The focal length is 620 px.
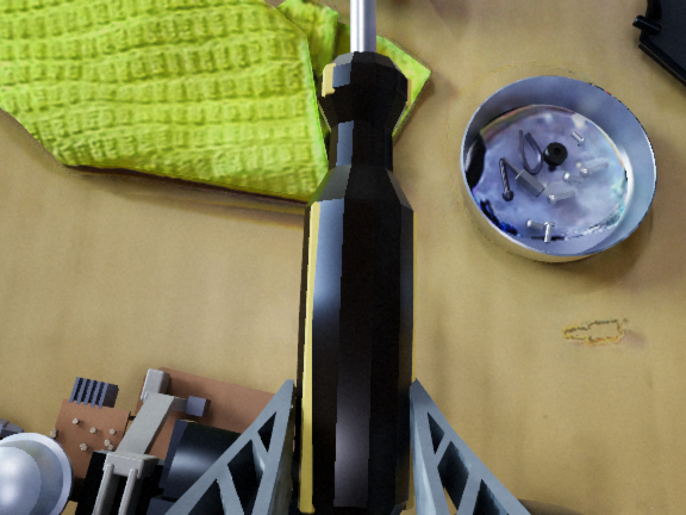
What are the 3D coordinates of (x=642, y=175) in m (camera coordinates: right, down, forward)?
(0.138, -0.038, 0.283)

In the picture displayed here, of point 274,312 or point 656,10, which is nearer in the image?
point 274,312

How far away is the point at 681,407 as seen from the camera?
0.266 metres

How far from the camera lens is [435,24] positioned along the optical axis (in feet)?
1.045

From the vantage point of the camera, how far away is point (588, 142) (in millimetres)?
297

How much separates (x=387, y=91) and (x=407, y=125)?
0.619 ft

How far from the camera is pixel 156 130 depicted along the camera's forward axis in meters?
0.281

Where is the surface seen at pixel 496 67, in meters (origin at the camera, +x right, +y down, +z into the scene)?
(0.077, -0.096, 0.312)

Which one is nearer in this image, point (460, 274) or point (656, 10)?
point (460, 274)

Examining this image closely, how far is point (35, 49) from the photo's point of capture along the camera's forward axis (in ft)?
0.946

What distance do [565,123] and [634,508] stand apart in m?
0.176

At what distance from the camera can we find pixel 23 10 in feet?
0.955

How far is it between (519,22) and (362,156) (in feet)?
0.797

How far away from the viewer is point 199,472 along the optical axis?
0.187 metres

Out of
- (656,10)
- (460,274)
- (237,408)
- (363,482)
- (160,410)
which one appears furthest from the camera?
(656,10)

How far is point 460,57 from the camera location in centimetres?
31.3

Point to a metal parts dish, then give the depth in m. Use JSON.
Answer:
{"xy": [611, 131], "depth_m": 0.297}

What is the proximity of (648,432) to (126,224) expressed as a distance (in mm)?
249
